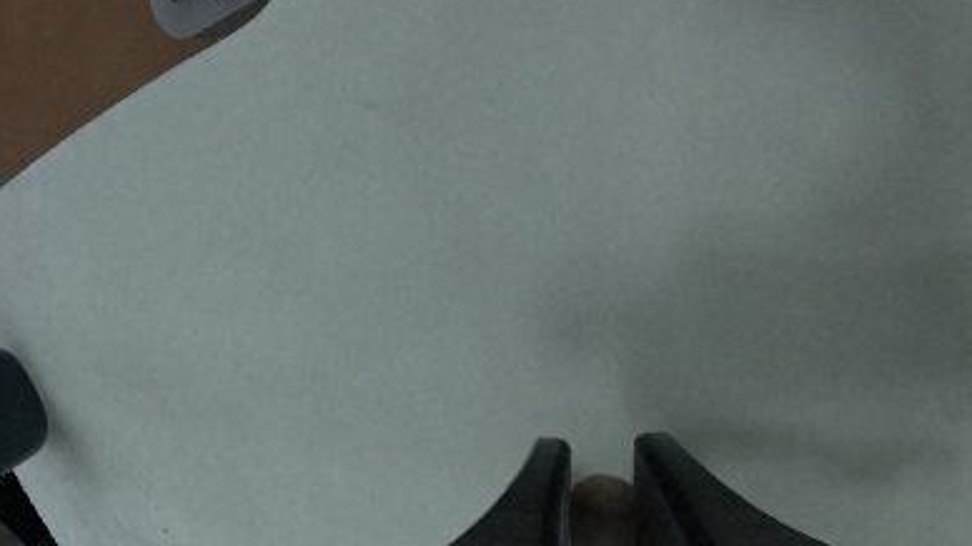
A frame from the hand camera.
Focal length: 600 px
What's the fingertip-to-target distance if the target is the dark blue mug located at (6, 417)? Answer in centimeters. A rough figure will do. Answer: ~44 cm
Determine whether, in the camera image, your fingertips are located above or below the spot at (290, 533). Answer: above
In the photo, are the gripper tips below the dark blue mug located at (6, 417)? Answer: yes
